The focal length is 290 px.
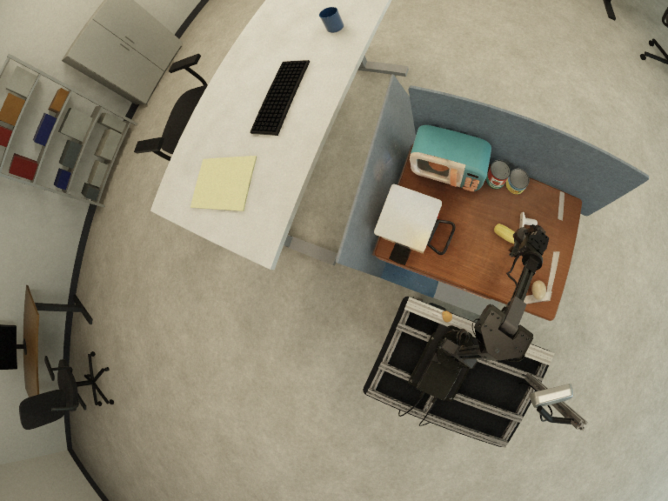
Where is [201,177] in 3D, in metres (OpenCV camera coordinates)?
(-0.537, -0.298, 1.079)

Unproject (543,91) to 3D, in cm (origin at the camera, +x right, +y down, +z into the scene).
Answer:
(132.2, -100.3, 132.8)

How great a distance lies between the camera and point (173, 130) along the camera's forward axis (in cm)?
158.1

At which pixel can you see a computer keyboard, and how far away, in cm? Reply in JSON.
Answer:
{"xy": [296, 72], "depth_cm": 99.5}

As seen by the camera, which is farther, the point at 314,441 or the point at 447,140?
the point at 314,441

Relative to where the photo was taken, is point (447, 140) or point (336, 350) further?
point (336, 350)

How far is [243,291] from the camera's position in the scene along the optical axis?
1784 millimetres

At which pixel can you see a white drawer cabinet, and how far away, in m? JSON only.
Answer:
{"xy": [402, 226], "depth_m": 0.764}

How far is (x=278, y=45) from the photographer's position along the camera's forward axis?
1082 mm

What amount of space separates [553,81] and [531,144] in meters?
1.434

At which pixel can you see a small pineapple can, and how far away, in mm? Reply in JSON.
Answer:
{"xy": [515, 187], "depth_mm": 720}

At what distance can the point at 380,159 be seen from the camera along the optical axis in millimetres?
824

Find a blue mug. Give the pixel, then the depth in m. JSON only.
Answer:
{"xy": [335, 19], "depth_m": 0.921}

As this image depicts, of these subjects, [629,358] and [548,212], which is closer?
[548,212]

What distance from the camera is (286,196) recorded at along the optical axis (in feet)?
3.078

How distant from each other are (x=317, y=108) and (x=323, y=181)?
2.493ft

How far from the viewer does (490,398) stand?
0.722 meters

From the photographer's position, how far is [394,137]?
2.819 ft

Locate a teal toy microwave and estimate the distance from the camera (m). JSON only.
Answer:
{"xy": [455, 159], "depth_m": 0.691}

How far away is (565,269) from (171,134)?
2109 mm

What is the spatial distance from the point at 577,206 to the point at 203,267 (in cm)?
209.4

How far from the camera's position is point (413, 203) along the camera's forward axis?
2.501 feet
